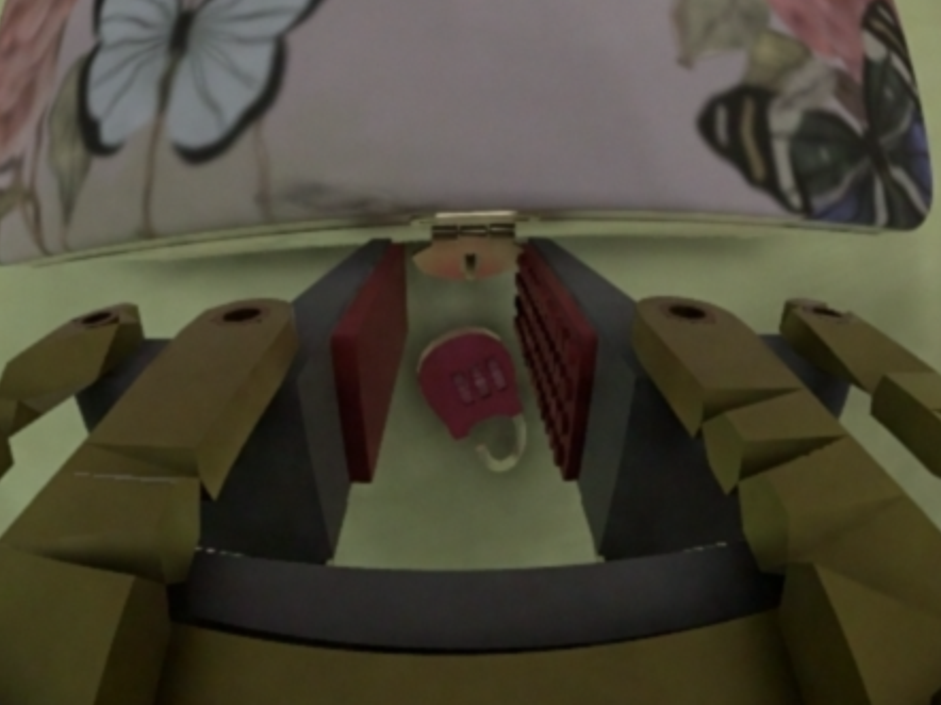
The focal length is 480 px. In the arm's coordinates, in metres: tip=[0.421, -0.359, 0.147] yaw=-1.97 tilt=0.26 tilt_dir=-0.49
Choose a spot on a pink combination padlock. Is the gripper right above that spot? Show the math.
Pink combination padlock: pixel (450, 388)
Where the gripper would land: (455, 284)
Offset right in the picture ≈ -0.003 m
Offset up in the picture ≈ -0.033 m
Picture right, in the arm's axes = (cos(yaw), sin(yaw)) = (cos(-1.97), sin(-1.97)) = (-0.389, -0.921)
Picture up, in the arm's axes = (-sin(yaw), cos(yaw)) = (0.921, -0.389)
Move = offset right · picture right + offset up · picture up = -0.003 · (-0.389, -0.921) + (-0.033) · (0.921, -0.389) = (-0.029, 0.016) m
Target = tip + move = (0.421, -0.359) + (-0.029, 0.016) = (0.392, -0.343) m
Length of the move = √((-0.029)² + 0.016²) = 0.033 m
Lined up (within 0.02 m)? 0.033 ≥ 0.02, so no
